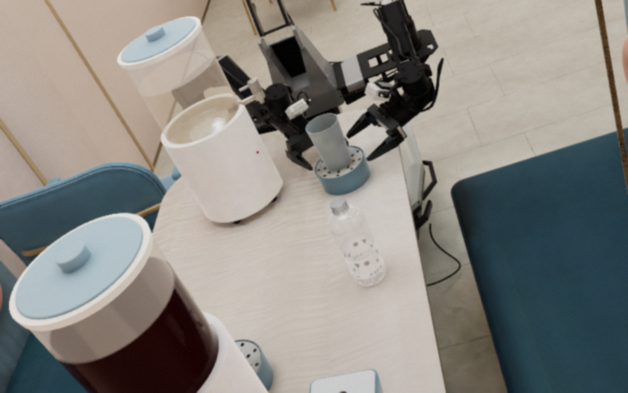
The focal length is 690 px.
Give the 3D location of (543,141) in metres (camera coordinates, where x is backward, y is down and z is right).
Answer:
(-2.633, -0.209, 0.870)

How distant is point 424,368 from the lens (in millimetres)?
1091

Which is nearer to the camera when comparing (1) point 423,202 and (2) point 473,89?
(1) point 423,202

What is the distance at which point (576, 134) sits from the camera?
2588 millimetres

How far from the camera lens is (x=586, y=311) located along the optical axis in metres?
1.438

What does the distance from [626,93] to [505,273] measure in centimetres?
142.5

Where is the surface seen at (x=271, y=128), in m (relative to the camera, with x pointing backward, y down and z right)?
(-2.166, -0.213, -0.131)

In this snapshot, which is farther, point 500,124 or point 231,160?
point 500,124

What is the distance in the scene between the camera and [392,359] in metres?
1.129

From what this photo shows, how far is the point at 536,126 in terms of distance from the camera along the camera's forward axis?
2723mm

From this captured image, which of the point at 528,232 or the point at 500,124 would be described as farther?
the point at 500,124

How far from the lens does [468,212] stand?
1824 mm

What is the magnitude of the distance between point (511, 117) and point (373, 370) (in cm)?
203.7

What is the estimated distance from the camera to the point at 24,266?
2436 millimetres

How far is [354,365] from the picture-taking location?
3.767 feet

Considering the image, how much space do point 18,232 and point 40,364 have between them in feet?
1.529

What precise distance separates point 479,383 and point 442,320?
0.268 meters
